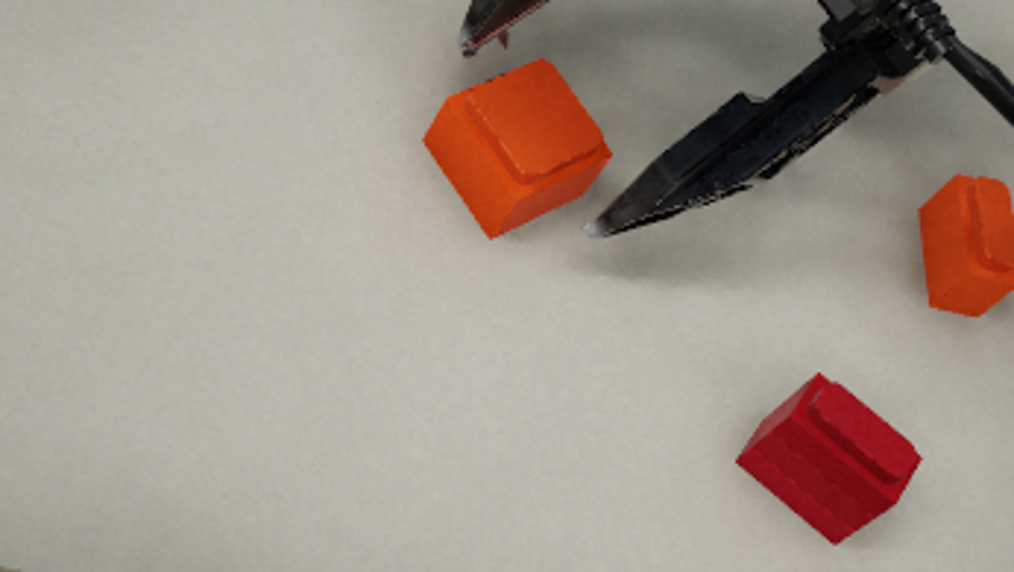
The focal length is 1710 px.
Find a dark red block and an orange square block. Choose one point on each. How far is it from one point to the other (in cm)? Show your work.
Dark red block: at (866, 470), depth: about 38.8 cm
Orange square block: at (546, 156), depth: about 40.6 cm
Difference across the image: about 10.2 cm
Depth difference = 40.6 - 38.8 = 1.8 cm
Total distance = sqrt(difference across the image^2 + depth difference^2) = sqrt(10.2^2 + 1.8^2) = 10.4 cm
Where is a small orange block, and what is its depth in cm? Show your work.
Position in the image: (974, 236)
Opposite edges: (962, 176), (978, 316)
Size in pixels = sqrt((978 - 962)^2 + (316 - 176)^2) = 141 px
Real size: about 3.8 cm
Depth = focal length * real size / size in pixels = 1710 * 3.8 / 141 = 46.1 cm
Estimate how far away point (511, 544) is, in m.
0.38
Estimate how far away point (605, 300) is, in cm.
42.2
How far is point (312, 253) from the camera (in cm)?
39.8
